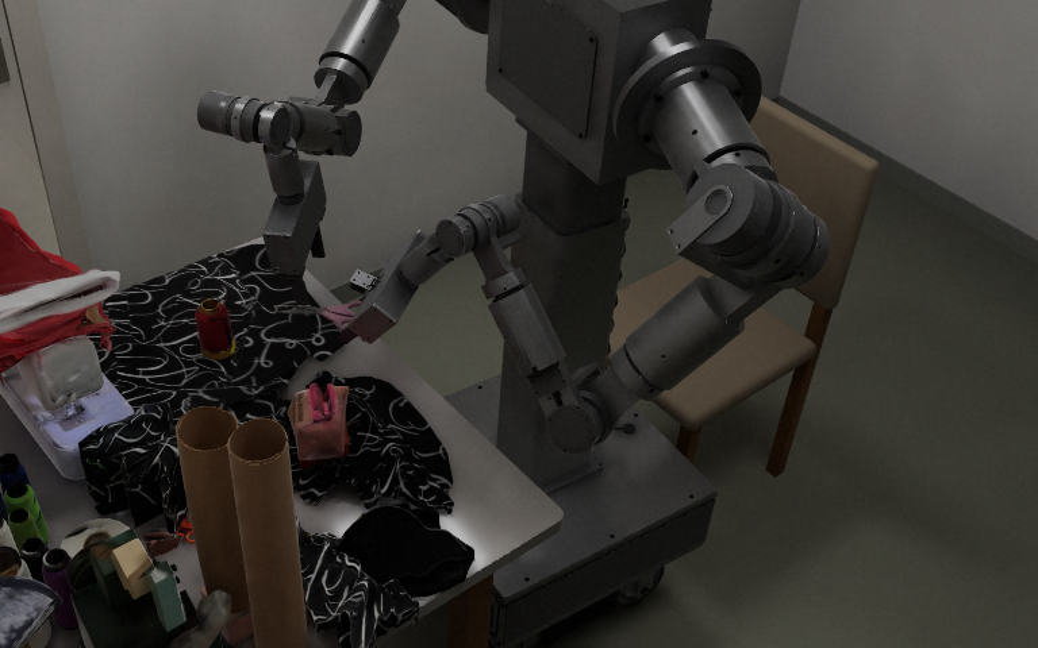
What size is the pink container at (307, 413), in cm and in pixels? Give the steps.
Real span ~ 12.1 cm
Opposite edges: (317, 383), (317, 458)
Apparent span = 458 - 383 = 75 px
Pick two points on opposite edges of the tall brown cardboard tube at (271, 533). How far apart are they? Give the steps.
Real span ~ 6.8 cm
Opposite edges: (240, 537), (297, 531)
Apparent span = sqrt((297 - 240)**2 + (537 - 531)**2) = 57 px
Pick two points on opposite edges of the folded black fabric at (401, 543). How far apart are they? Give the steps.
Real span ~ 17.4 cm
Opposite edges: (367, 512), (450, 587)
Apparent span = sqrt((450 - 367)**2 + (587 - 512)**2) = 112 px
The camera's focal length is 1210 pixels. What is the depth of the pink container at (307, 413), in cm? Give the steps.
Depth = focal length * real span / apparent span = 1210 * 12.1 / 75 = 195.2 cm
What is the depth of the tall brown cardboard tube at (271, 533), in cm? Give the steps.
Depth = focal length * real span / apparent span = 1210 * 6.8 / 57 = 144.4 cm
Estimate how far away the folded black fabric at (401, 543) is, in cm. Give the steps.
Depth = focal length * real span / apparent span = 1210 * 17.4 / 112 = 188.0 cm
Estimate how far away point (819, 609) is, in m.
2.766
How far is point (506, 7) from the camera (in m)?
1.902
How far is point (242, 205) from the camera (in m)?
3.046
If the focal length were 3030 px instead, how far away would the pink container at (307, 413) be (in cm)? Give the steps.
Depth = focal length * real span / apparent span = 3030 * 12.1 / 75 = 488.8 cm
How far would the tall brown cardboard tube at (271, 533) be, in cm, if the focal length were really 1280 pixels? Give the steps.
Depth = focal length * real span / apparent span = 1280 * 6.8 / 57 = 152.7 cm
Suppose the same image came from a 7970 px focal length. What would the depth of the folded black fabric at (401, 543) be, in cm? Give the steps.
Depth = focal length * real span / apparent span = 7970 * 17.4 / 112 = 1238.2 cm
